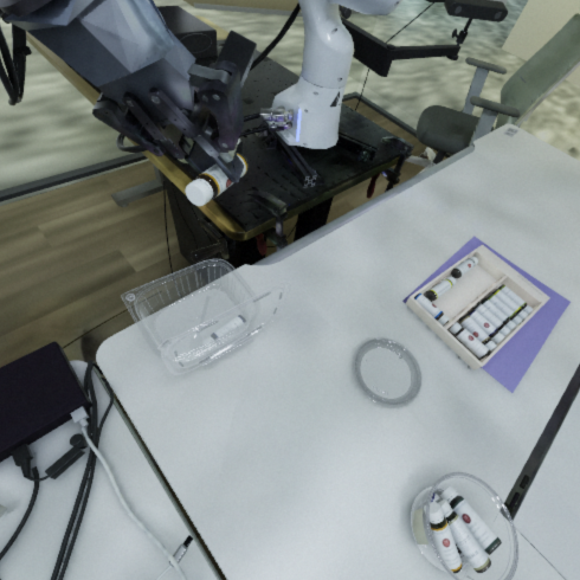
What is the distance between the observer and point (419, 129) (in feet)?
5.828

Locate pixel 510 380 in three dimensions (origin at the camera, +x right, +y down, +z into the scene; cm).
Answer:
(41.5, 17.0, 59.1)

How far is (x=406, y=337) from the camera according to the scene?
62.0cm

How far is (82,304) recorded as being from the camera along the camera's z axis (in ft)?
4.497

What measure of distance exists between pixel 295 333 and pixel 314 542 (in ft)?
1.003

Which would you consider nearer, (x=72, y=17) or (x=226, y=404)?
(x=72, y=17)

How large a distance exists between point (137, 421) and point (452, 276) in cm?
67.3

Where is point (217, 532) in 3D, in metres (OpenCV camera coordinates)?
(-0.091, 0.309, 0.419)

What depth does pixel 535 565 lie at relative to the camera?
434 millimetres

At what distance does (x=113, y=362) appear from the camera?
0.529 meters

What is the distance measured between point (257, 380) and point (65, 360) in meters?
0.285

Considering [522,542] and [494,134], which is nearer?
[522,542]

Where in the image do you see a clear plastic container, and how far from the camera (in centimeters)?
(176, 307), 59.9 centimeters

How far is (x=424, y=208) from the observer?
33.93 inches

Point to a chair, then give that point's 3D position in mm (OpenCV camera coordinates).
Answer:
[453,135], at (898, -840, 1736)

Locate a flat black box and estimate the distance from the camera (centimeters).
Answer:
(55, 398), 46.5 centimeters

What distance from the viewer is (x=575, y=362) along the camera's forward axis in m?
0.635

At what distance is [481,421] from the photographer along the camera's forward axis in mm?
541

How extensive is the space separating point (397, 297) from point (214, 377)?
0.395m

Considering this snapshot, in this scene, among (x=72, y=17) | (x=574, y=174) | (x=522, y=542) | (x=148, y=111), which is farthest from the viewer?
(x=574, y=174)
